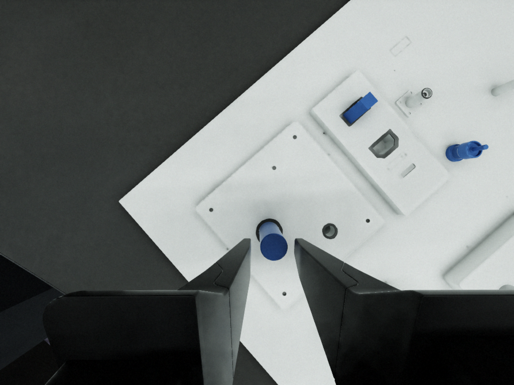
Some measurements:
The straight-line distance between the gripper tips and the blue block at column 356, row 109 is twelve centimetres.
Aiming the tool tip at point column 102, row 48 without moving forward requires fifteen centimetres to the left and fifteen centimetres up.
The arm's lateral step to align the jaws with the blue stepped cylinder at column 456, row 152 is fifteen centimetres to the right.
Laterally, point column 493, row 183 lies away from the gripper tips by twenty centimetres to the right.
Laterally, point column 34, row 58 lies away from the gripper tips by twenty-one centimetres to the left.
